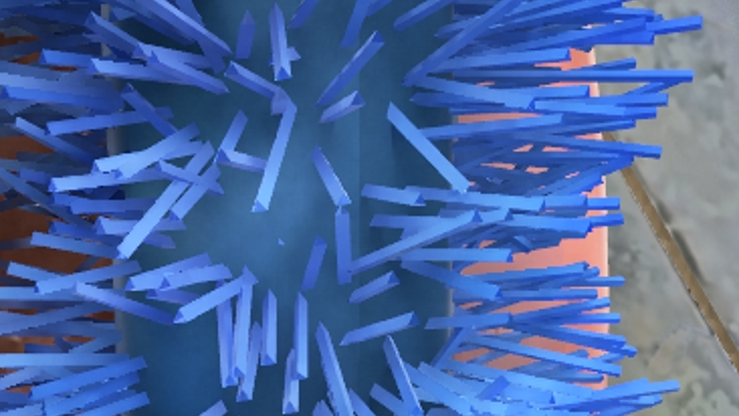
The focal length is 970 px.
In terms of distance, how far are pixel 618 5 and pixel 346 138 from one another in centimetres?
1.8

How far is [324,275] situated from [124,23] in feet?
0.06

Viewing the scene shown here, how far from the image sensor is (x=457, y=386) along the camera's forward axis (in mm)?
60

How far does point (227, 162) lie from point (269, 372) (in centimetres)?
1.6

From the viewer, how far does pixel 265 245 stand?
0.06 m

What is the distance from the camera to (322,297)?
0.188 ft

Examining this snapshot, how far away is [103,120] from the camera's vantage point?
0.06 m

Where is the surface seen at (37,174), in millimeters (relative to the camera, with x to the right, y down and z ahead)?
(-20, -2, 59)

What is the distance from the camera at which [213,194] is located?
0.185 feet

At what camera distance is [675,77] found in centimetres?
6.2

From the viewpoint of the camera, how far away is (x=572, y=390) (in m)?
0.06

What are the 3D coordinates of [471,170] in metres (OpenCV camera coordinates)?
(0.007, -0.003, 0.066)

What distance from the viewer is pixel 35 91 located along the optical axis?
5.5 centimetres

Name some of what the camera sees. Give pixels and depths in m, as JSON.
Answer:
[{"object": "blue bristle brush", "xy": [233, 104], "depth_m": 0.056}]

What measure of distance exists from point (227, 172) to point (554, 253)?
0.09 meters
